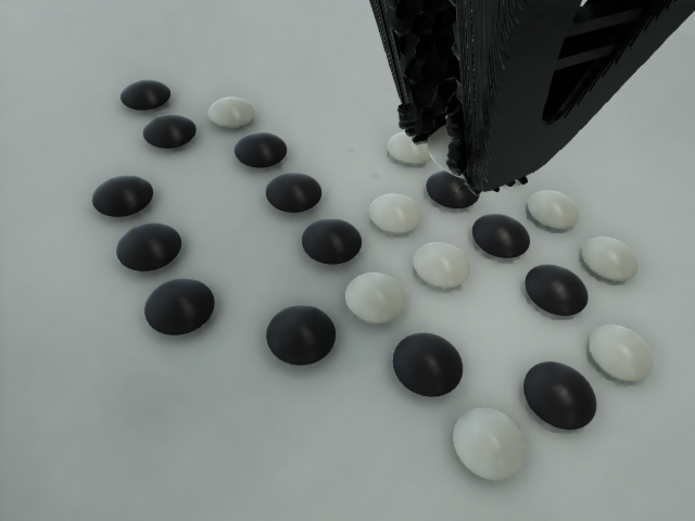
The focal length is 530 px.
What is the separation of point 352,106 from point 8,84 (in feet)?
0.432

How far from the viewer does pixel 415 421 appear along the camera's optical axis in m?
0.129

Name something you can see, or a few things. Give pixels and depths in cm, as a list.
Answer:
- white go stone (219, 113): 19.2 cm
- black go stone (324, 232): 15.7 cm

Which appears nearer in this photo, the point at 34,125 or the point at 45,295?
the point at 45,295

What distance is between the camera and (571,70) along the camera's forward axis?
0.253 feet

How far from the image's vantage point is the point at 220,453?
0.398 feet

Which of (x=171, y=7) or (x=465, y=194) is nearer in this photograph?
(x=465, y=194)

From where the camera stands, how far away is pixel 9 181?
170mm

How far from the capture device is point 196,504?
0.374ft

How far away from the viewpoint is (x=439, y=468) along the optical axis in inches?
4.82

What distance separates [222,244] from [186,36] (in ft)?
0.402

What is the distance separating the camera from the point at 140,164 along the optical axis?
17.9 centimetres

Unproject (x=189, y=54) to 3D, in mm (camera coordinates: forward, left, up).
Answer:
(223, 67, 87)

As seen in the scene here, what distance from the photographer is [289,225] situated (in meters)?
0.166

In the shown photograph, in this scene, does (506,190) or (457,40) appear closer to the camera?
(457,40)

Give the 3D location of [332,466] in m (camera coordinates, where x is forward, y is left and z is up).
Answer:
(0.121, 0.003, -0.047)

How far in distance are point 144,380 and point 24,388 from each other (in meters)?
0.028

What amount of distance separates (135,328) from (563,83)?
11.6 centimetres
